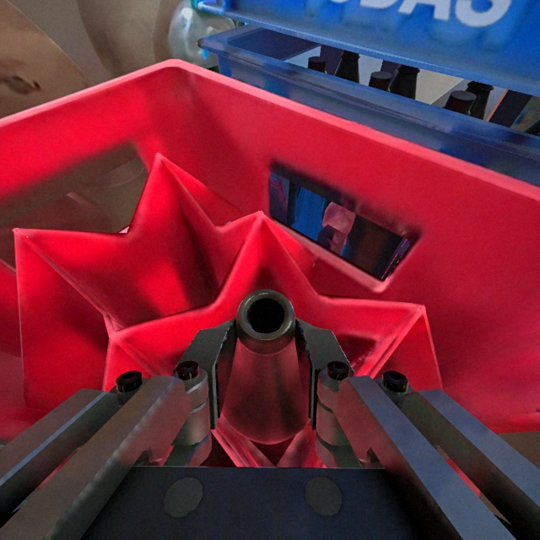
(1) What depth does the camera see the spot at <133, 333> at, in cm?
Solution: 12.0
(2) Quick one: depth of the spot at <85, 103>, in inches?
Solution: 8.5
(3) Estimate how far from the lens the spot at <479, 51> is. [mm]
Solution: 161
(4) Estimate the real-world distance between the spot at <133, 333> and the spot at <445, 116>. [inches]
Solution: 9.4
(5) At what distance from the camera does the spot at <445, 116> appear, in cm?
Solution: 18.0
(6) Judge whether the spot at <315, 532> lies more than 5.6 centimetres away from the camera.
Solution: no
